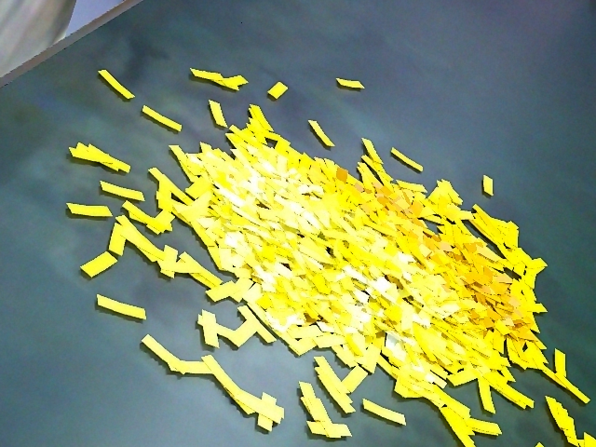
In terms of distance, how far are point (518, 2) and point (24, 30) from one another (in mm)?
415

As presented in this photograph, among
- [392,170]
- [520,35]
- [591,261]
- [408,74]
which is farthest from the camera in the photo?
[520,35]

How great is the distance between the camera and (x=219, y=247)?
1.422 feet

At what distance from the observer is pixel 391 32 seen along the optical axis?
2.167ft

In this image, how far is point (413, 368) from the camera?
0.440m

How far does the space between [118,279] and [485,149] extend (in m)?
0.256

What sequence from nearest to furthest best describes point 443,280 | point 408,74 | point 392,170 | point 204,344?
point 204,344 → point 443,280 → point 392,170 → point 408,74

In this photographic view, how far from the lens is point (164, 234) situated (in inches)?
16.76

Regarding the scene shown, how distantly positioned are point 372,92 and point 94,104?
16.3 cm

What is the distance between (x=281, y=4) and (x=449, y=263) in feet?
0.553

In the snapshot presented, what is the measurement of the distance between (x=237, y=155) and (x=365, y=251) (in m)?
0.056

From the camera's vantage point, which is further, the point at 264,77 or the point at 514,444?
the point at 264,77

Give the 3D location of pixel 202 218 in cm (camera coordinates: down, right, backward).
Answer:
(-0.2, -2.9, -44.2)

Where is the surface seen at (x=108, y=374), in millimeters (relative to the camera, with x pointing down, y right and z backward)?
(38, -47, -362)

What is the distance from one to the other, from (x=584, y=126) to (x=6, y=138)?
36.4 cm

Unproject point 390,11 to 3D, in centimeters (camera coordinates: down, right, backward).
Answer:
(-9.9, 4.3, -68.1)

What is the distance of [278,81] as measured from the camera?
1.811 ft

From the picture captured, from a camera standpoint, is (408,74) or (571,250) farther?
(408,74)

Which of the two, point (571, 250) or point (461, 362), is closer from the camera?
point (461, 362)

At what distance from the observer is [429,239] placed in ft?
1.662

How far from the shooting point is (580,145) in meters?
0.681

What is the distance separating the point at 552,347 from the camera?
19.90 inches

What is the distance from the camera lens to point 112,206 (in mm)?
422
